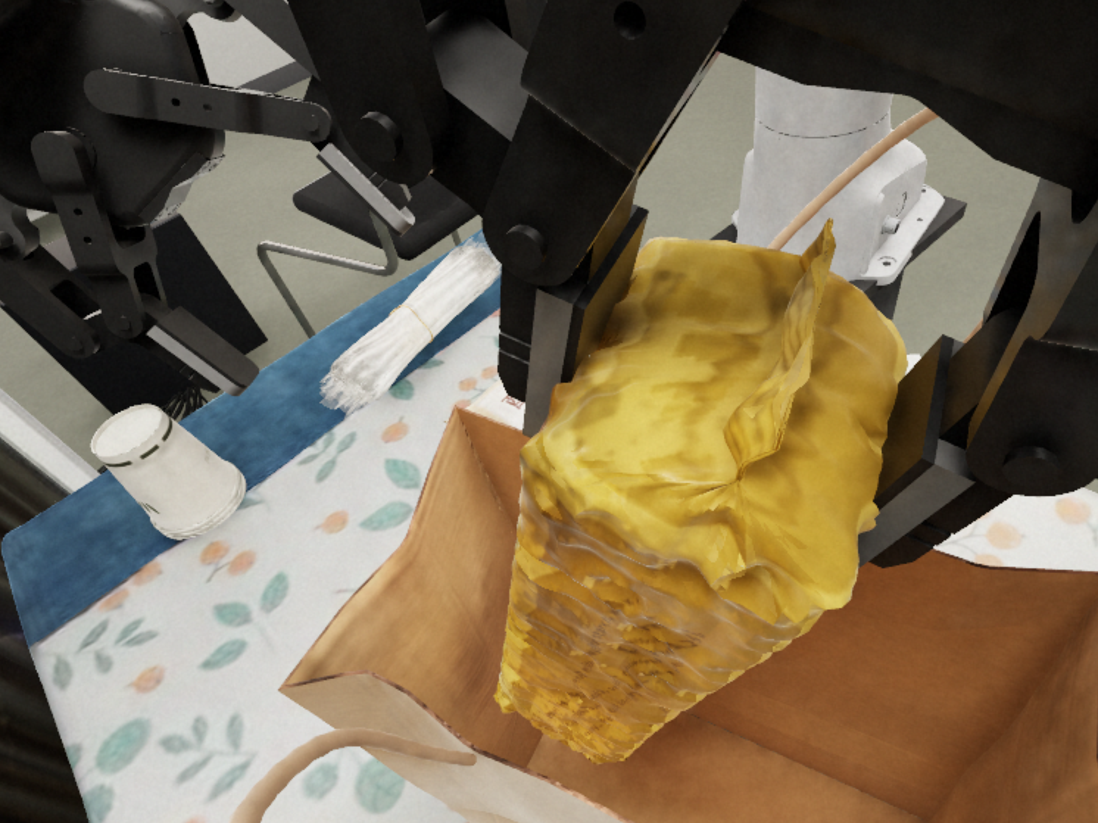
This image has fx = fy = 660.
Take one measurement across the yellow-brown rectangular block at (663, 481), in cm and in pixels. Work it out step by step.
True span ~ 4.8 cm
Endpoints: (519, 454), (875, 522)
Span in pixels = sqrt((875 - 519)**2 + (522 - 454)**2) = 362 px
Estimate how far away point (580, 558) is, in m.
0.10
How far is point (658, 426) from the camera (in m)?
0.08
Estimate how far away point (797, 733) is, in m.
0.34
